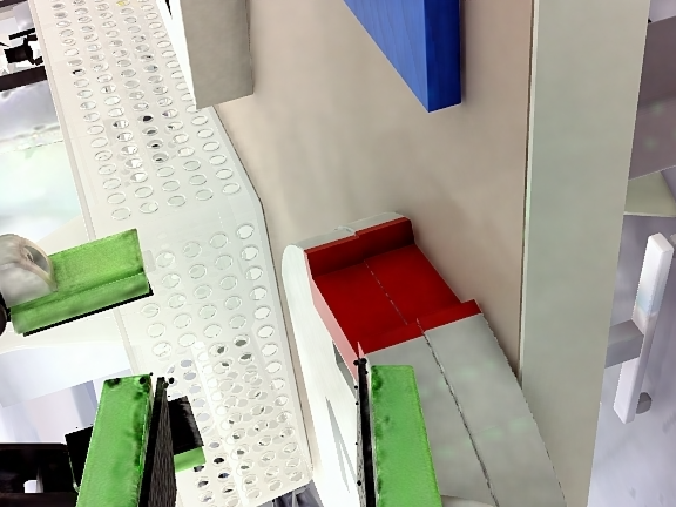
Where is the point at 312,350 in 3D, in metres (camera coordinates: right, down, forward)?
(-0.006, 0.024, 0.257)

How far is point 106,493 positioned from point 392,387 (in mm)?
41

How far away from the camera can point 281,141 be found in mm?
362

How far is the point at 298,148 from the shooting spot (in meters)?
0.33

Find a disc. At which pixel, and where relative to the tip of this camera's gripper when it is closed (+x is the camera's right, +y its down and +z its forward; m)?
(508, 467), offset (0.041, 0.012, 0.030)

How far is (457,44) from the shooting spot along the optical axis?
16.8 cm

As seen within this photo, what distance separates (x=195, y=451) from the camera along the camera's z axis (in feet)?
1.00

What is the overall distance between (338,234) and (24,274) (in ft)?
0.28

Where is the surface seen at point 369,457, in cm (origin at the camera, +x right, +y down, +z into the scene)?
(0.4, 2.6, 13.1)

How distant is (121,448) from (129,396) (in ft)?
0.04

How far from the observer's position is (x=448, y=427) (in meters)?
0.19

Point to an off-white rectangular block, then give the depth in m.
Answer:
(221, 27), 0.350 m

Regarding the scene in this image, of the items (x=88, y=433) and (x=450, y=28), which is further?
(x=88, y=433)

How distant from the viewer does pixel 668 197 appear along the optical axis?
1.93m

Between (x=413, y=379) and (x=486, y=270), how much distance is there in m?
0.05

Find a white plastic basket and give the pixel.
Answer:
(215, 378)

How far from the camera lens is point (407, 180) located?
0.22 m

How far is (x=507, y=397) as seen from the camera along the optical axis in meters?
0.19

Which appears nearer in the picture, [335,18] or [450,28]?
[450,28]

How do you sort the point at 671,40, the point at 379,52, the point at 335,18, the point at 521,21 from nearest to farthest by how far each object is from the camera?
the point at 521,21 → the point at 379,52 → the point at 335,18 → the point at 671,40
